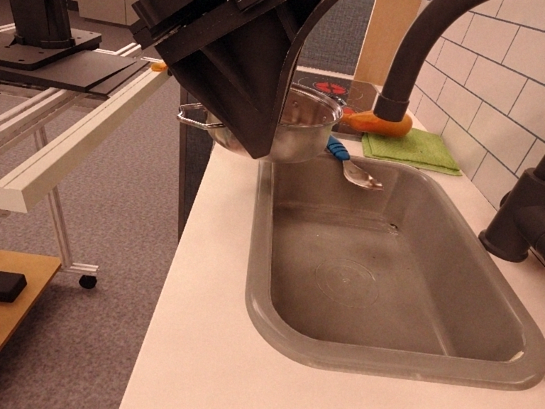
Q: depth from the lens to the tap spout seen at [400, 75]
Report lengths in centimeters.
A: 26.0
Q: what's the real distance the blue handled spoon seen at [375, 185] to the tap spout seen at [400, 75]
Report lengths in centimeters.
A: 11.1
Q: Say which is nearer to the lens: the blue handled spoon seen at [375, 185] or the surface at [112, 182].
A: blue handled spoon seen at [375, 185]
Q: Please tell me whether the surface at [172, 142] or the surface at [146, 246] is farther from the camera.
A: surface at [172, 142]
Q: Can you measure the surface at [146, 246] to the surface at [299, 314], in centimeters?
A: 94.1
